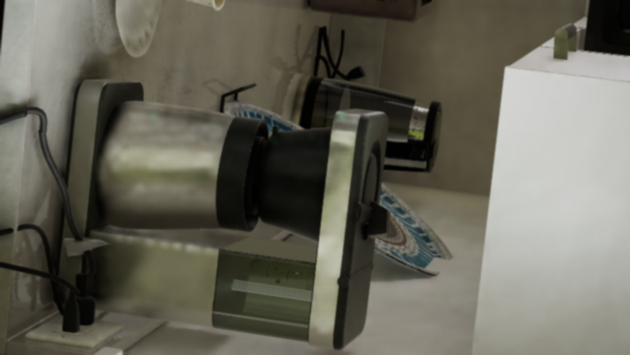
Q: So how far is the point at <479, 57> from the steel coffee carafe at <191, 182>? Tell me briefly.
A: Somewhere around 1.62 m.
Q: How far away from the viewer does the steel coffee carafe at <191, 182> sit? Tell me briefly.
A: Estimated at 2.20 m.
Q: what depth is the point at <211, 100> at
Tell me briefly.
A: About 2.89 m.
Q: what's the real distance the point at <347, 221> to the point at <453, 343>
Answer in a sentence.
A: That's roughly 0.33 m.
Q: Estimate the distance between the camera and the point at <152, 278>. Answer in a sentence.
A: The point at <152, 278> sits about 2.21 m away.
